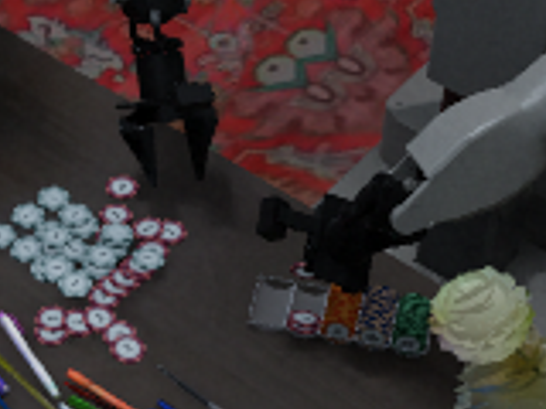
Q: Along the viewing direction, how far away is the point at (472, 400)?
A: 6.4 ft.
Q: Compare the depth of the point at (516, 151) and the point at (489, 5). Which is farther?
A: The point at (489, 5).
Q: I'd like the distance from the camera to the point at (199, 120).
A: 7.9 ft.
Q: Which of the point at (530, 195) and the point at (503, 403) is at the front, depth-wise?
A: The point at (503, 403).
